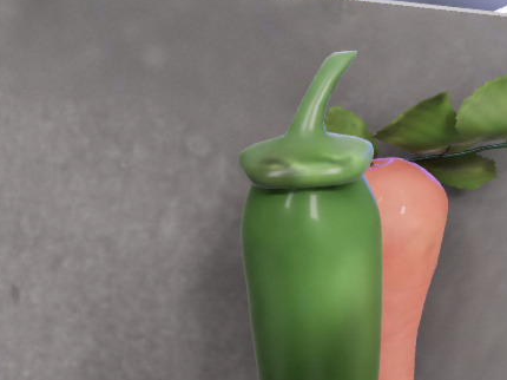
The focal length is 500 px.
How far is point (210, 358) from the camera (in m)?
0.198
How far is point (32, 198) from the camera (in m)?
0.194
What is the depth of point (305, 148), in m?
0.091
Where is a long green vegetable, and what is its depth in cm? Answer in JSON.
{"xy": [300, 241], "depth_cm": 8.9}
